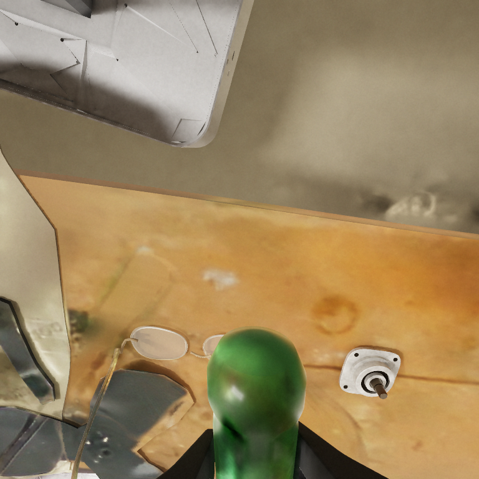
**Question:** How far is the dark metal bracket from the end of the gripper fingers (cm)?
**Answer:** 28.6 cm.

**Question:** fingertips—the eyeglasses near (153, 347) distance (cm)?
**Answer:** 20.1 cm.

